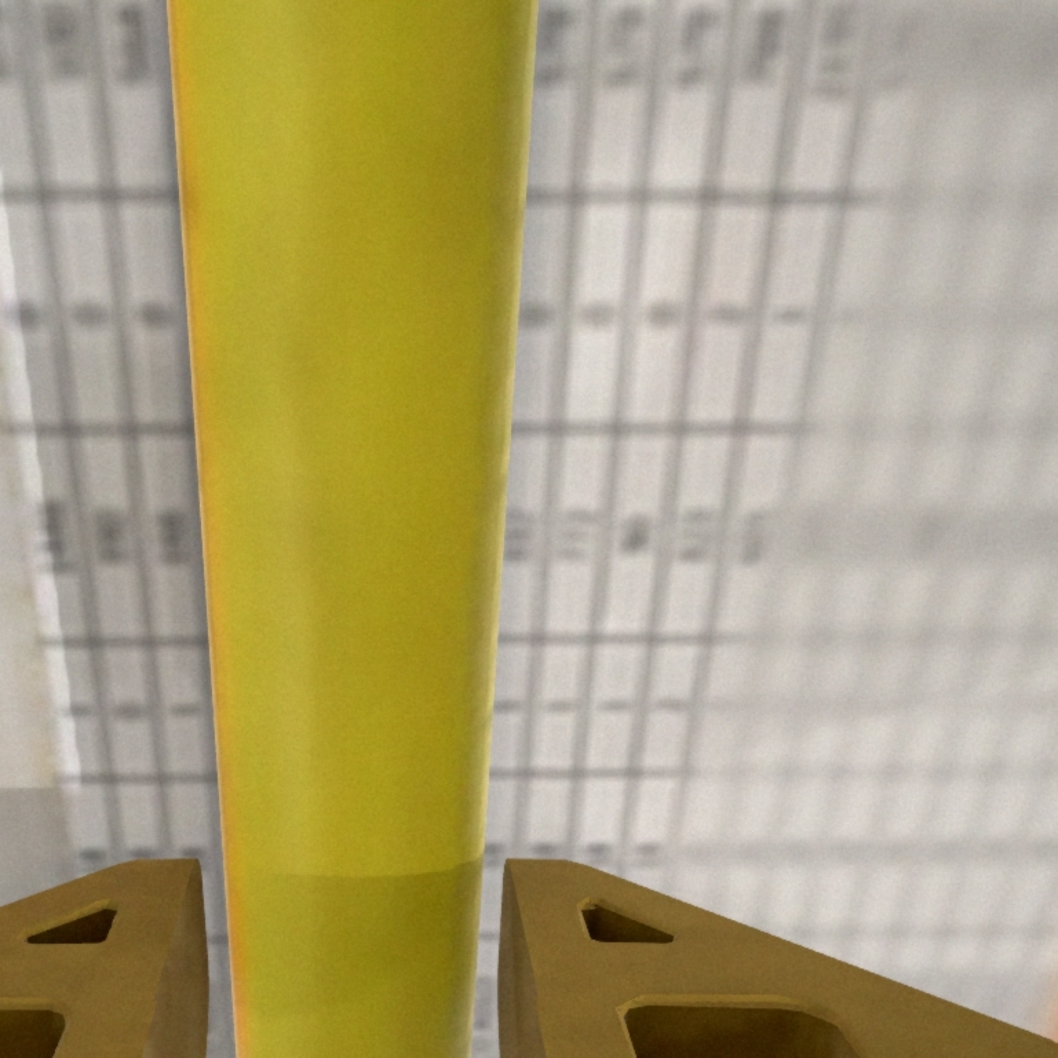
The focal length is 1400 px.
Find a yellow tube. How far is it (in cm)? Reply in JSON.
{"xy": [324, 416], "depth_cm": 7.0}
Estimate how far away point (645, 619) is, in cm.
9.6
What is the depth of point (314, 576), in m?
0.075
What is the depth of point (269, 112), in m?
0.063
